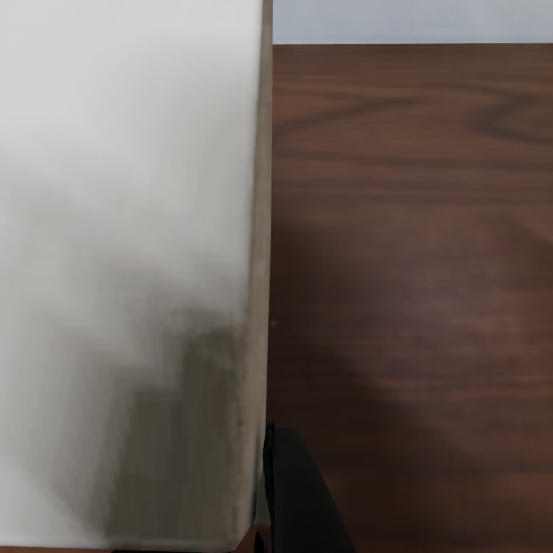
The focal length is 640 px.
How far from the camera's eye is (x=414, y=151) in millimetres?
359

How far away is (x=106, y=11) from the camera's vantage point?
2.48 inches

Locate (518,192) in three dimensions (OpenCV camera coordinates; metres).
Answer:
(0.127, -0.044, 0.338)

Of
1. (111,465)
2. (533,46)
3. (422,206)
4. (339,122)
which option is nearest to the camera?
(111,465)

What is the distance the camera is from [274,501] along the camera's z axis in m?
0.071

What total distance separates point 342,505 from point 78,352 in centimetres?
19.3

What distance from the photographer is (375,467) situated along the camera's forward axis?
9.27 inches

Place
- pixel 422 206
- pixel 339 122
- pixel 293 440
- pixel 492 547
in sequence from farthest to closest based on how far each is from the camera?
1. pixel 339 122
2. pixel 422 206
3. pixel 492 547
4. pixel 293 440

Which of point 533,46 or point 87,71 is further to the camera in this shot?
point 533,46

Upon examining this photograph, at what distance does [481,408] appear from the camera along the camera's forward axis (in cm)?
25.3

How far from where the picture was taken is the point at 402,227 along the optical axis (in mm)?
319

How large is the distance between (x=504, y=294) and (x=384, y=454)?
10.1cm

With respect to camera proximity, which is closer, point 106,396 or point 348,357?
point 106,396

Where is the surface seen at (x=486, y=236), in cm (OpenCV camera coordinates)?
(10.3, -2.0, 31.6)

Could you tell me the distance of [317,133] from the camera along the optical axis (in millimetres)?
369

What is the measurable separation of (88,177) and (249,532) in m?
0.189

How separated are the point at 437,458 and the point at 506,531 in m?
0.033

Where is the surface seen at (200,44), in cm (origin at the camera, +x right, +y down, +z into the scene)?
(-0.7, -2.2, 6.2)

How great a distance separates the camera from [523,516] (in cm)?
22.5

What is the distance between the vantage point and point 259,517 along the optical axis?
82 mm

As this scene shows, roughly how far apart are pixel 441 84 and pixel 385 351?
0.211 metres

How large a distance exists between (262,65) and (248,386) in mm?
33
